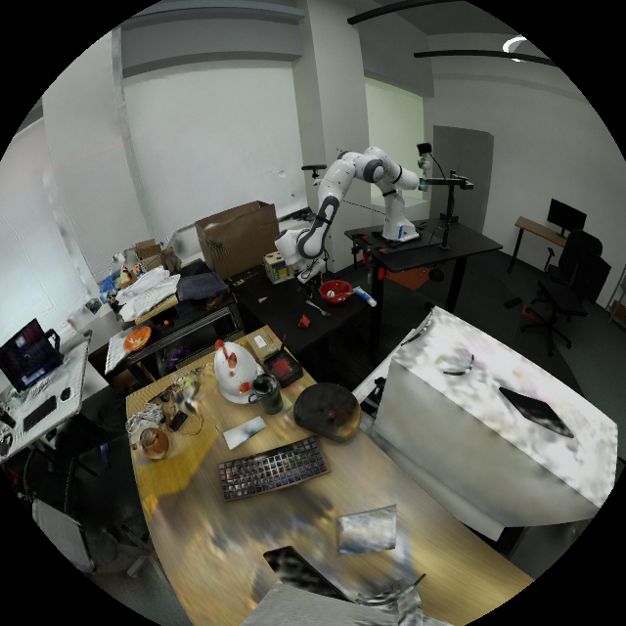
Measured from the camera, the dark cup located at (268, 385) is 68.7 cm away.
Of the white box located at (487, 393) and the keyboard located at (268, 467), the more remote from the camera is the keyboard.
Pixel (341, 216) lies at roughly 237.2 cm from the camera.
